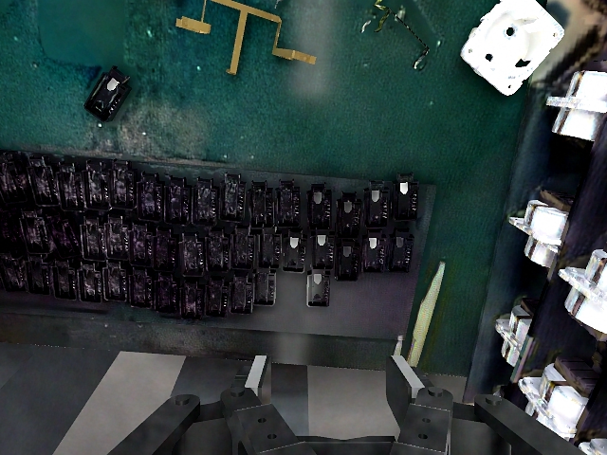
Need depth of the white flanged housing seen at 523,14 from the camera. Somewhere near 23.9 centimetres.
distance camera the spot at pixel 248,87 Looks like 26.7 centimetres.
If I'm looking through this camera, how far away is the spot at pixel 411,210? It's roughly 29.3 centimetres from the lens.
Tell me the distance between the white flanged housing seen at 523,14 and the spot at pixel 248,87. About 17.5 centimetres apart.
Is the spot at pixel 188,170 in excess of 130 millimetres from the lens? yes
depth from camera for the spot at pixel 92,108 27.0 centimetres from the camera.
